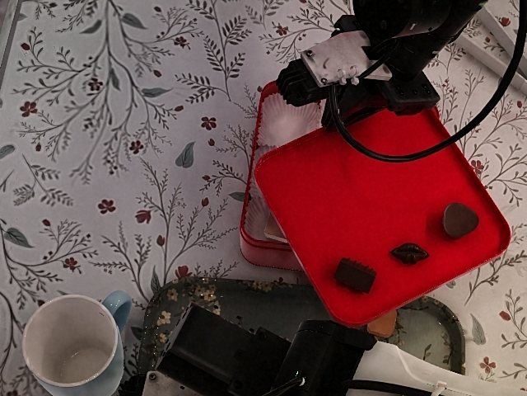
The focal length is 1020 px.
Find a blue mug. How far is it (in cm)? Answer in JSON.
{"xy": [85, 355], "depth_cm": 98.1}
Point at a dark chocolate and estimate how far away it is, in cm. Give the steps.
Pixel: (416, 252)
Opposite edges: (403, 263), (417, 244)
Apparent size = sqrt((417 - 403)^2 + (263 - 244)^2) = 24 px
Actual size: about 2.1 cm
Distance = focal length * actual size / apparent size = 1020 * 2.1 / 24 = 89.2 cm
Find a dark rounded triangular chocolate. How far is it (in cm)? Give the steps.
Pixel: (454, 225)
Opposite edges: (443, 221), (479, 221)
Apparent size = 479 - 443 = 36 px
Actual size: about 3.3 cm
Distance = focal length * actual size / apparent size = 1020 * 3.3 / 36 = 93.5 cm
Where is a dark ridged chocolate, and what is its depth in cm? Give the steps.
Pixel: (345, 271)
Opposite edges: (337, 266), (373, 282)
Apparent size = sqrt((373 - 337)^2 + (282 - 266)^2) = 39 px
Actual size: about 3.4 cm
Distance = focal length * actual size / apparent size = 1020 * 3.4 / 39 = 88.9 cm
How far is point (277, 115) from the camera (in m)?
1.095
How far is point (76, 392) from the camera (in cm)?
87.7
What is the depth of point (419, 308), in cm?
100.2
